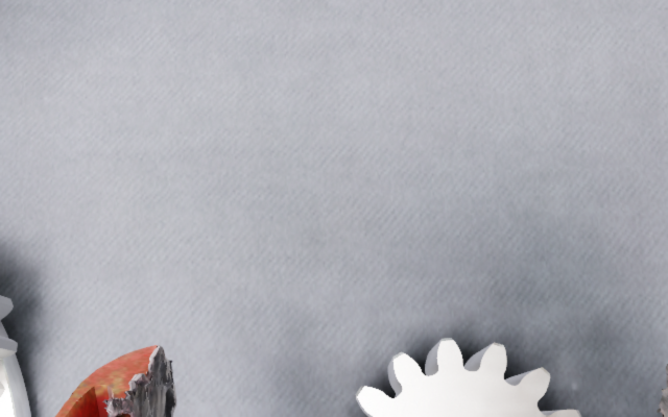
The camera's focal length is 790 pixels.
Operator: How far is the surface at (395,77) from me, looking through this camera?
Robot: Estimated at 17.3 cm.
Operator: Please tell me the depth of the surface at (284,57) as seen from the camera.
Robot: That's 17.6 cm.
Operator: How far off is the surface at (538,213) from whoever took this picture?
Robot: Somewhere near 16.4 cm.
